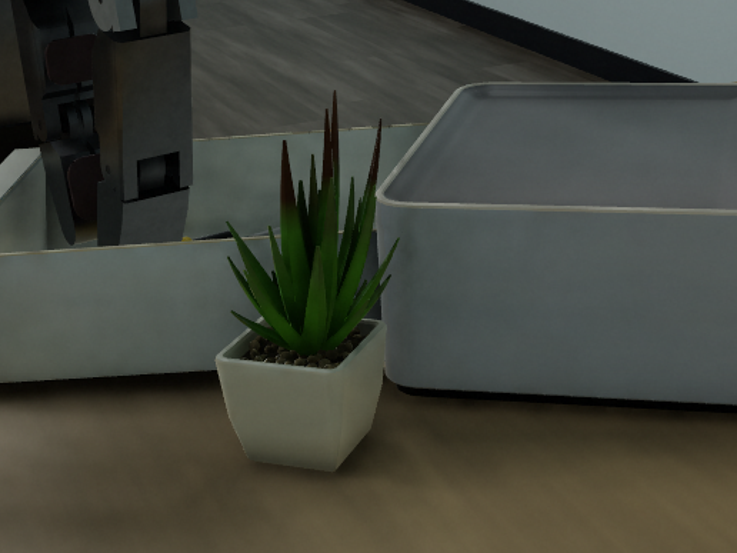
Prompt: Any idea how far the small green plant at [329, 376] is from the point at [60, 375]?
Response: ~6.3 inches.

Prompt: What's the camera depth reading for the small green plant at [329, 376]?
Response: ~22.2 inches.

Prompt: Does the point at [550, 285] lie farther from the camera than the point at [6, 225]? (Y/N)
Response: N.

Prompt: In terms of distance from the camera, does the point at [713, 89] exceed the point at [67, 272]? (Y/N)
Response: Y.

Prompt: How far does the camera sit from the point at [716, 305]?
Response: ~23.4 inches.

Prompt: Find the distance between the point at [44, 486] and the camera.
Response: ~23.3 inches.

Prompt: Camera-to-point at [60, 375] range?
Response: ~26.3 inches.

